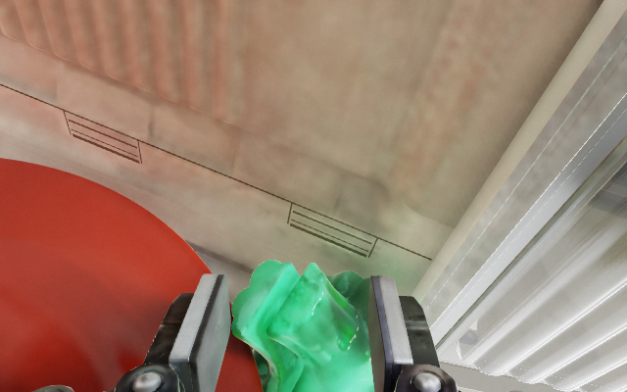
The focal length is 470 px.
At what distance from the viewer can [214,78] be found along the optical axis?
156mm

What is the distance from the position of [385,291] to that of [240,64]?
0.270ft

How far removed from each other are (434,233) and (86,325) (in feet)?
0.451

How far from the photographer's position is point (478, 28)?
111 mm

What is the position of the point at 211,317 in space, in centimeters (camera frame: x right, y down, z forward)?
(-2.6, 3.0, 11.8)

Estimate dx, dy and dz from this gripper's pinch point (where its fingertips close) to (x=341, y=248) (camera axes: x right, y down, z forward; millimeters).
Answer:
(16, -11, 40)

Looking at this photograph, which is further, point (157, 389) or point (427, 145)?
point (427, 145)

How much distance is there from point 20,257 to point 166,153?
0.246ft

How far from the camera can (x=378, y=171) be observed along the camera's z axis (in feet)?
0.517

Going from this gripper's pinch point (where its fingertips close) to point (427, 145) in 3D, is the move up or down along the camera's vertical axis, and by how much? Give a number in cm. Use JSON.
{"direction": "up", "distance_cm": 4.6}

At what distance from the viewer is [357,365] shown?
15.3 centimetres

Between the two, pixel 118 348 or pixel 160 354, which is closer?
pixel 160 354

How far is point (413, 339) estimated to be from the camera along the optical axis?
0.373ft

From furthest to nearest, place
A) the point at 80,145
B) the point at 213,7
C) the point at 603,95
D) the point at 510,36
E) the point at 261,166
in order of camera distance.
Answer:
the point at 80,145 > the point at 261,166 > the point at 213,7 > the point at 510,36 > the point at 603,95

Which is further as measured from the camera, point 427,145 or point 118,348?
point 118,348

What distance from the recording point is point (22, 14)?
0.167 meters

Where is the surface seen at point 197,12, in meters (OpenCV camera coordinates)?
(-0.034, -0.054, 0.139)

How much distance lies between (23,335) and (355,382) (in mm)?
129

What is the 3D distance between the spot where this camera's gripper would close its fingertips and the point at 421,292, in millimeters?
46

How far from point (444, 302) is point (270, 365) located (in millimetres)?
60

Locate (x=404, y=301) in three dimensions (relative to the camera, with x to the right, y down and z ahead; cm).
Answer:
(2.5, 2.9, 12.7)

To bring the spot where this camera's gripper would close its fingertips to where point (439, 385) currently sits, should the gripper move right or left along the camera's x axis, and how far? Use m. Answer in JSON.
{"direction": "right", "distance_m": 0.030}

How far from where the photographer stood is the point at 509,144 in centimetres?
12.2

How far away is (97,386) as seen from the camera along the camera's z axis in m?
0.173

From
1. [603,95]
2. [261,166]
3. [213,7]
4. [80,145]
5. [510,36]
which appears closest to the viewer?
[603,95]

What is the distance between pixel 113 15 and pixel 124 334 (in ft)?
0.374

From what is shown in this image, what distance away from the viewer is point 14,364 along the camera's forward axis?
0.174m
